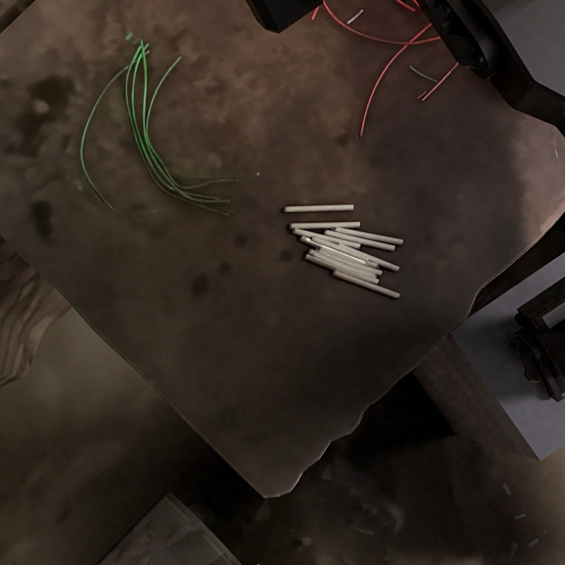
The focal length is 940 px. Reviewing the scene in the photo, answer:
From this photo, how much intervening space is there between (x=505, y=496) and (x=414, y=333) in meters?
0.915

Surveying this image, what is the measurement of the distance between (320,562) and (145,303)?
3.128 feet

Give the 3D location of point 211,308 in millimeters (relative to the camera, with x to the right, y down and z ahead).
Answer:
(-67, 24, 875)

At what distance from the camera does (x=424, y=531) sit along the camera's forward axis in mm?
1658

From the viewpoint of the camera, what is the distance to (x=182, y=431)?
5.723ft

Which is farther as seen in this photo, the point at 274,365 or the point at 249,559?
the point at 249,559

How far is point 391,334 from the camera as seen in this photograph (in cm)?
85.6

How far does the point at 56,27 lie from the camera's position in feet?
3.044

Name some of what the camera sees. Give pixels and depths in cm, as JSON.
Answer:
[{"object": "red wire", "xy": [410, 43], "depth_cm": 88.7}, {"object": "white tube", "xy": [303, 238], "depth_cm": 87.1}, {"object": "green wire", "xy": [236, 181], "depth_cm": 88.6}]

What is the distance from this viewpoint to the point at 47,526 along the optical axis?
1745mm

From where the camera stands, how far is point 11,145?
0.916 m

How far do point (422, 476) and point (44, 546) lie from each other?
2.338 ft

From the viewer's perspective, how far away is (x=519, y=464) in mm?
1672

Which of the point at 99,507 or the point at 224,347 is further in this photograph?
the point at 99,507

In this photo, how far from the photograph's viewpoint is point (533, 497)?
1661 millimetres

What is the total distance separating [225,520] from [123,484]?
0.202 meters

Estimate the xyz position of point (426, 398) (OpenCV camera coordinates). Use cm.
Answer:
(26.2, 21.0, 169.7)

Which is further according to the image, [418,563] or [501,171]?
[418,563]
